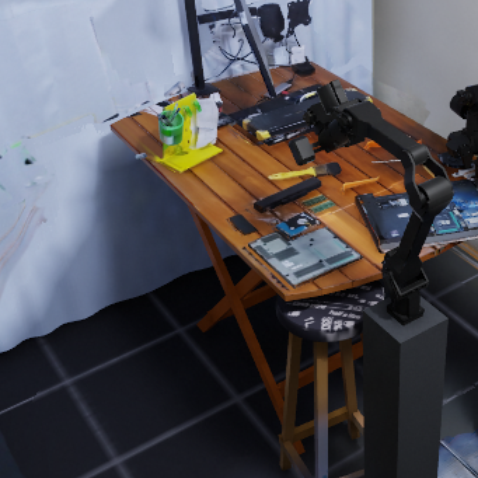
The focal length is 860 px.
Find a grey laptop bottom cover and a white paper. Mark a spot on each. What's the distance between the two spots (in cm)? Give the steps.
Grey laptop bottom cover: pixel (299, 268), depth ≈ 210.8 cm
White paper: pixel (210, 129), depth ≈ 262.4 cm
Difference across the image ≈ 49.5 cm
Depth difference = 262.4 − 210.8 = 51.6 cm
Total distance = √(difference across the image² + depth difference²) = √(49.5² + 51.6²) = 71.5 cm
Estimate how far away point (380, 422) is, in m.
2.127
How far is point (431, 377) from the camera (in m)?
2.034
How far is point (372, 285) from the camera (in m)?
2.174
